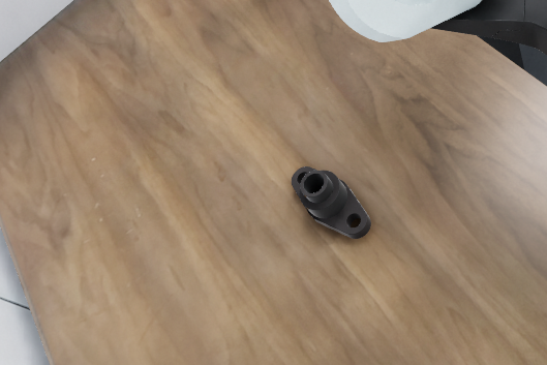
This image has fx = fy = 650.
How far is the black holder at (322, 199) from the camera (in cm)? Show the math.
Real size ≈ 4.9 cm
Edges: (311, 216), (350, 189)
Size in the image = √((350 − 311)² + (216 − 189)²) = 47 px
Depth = focal length × real size ÷ size in the image = 650 × 4.9 ÷ 47 = 67.8 cm
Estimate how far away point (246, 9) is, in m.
0.875
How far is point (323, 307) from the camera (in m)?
0.625
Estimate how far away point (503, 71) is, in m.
0.677
